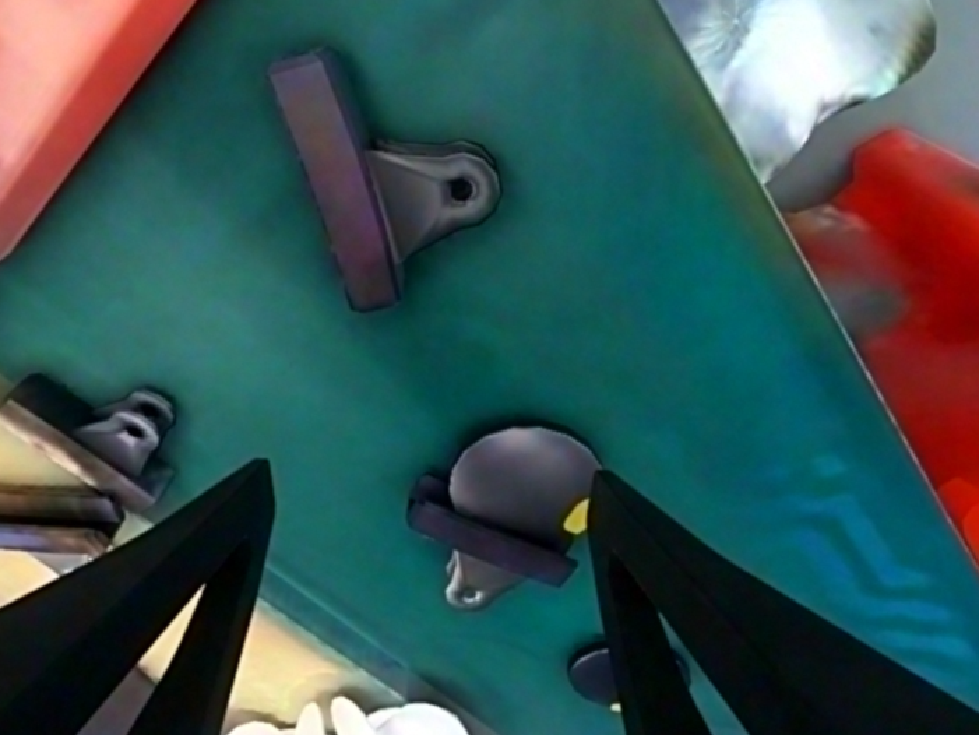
Prompt: the spot at (233,95) less than 24 cm from the end effector fingertips
Response: yes

Prompt: how far left or right do the fingers have to go to be in line with the spot at (355,697)
Measure in centimeters.
Response: left: 3.5 cm

Prompt: In gripper-forward terms, how far away is the spot at (355,697) from the tips, in centimeters?
Response: around 7.3 cm

Prompt: Along the gripper's own up/down axis, how far is the spot at (355,697) from the gripper's pointing line, in centimeters?
Response: down: 20.0 cm

